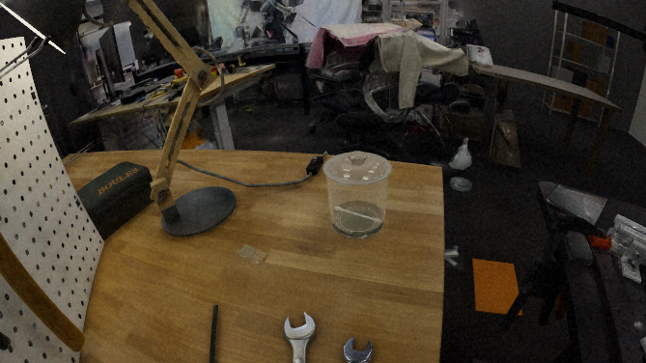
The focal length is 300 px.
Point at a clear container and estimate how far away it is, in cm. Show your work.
Location: (350, 209)
Edge pixels: (329, 208), (386, 207)
Size in the image = √((386 - 329)² + (208 - 207)²) = 57 px
True size ≈ 8.0 cm
Depth = focal length × true size / size in the image = 300 × 8.0 / 57 = 42.1 cm
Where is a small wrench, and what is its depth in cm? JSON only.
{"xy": [353, 358], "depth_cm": 27.9}
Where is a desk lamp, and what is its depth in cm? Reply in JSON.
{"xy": [210, 207], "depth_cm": 49.5}
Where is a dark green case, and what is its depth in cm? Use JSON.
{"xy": [104, 198], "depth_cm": 42.7}
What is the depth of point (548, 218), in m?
0.327
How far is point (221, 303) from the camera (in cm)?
34.4
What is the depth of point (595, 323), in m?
0.238
